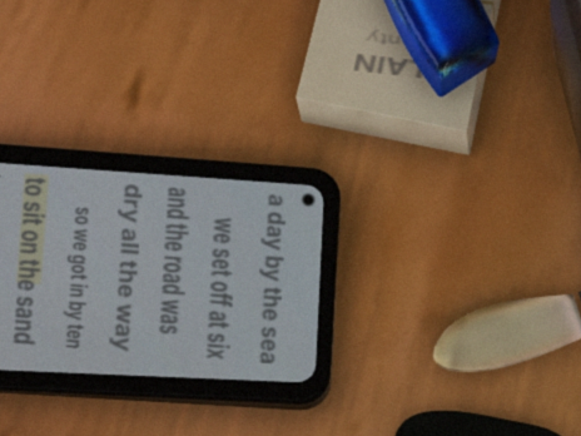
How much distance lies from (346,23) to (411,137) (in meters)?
0.042

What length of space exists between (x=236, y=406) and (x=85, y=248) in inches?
2.80

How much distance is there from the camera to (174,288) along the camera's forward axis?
108.6 cm

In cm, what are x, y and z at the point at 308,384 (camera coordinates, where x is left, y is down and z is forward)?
(-0.6, 5.2, 107.1)

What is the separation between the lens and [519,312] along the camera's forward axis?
1.083 meters

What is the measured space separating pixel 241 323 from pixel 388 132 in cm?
8.2

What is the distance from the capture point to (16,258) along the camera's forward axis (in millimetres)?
1095

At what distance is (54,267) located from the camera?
1093 mm

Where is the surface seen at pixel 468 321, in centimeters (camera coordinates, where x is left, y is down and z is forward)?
(-5.7, 3.3, 108.2)

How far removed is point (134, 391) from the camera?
1.076 m

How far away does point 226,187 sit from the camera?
1.095m

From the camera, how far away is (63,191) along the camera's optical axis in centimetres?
110.1

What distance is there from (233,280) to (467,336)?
7.7cm

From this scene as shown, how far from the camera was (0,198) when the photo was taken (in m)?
1.102
